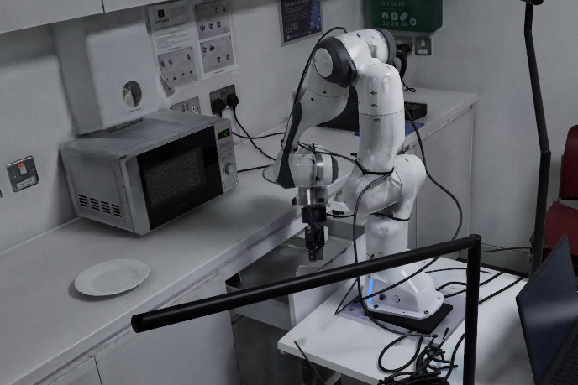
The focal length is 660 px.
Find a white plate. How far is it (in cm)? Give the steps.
Location: (107, 278)
Opposite edges: (74, 286), (148, 268)
Apparent span = √((148 − 74)² + (286 − 268)²) = 76 px
Actual span ≈ 18.7 cm
Depth = focal length × actual span ÷ apparent span = 660 × 18.7 ÷ 76 = 162.4 cm
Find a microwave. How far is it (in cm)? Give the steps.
Location: (174, 158)
Opposite edges: (72, 199), (233, 144)
Apparent span = √((233 − 72)² + (199 − 144)²) = 170 px
Actual span ≈ 53.4 cm
Depth = focal length × actual span ÷ apparent span = 660 × 53.4 ÷ 170 = 207.3 cm
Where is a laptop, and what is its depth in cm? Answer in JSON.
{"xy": [572, 355], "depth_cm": 155.6}
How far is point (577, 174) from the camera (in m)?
2.828
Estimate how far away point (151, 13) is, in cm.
220.8
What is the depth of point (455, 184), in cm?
319.5
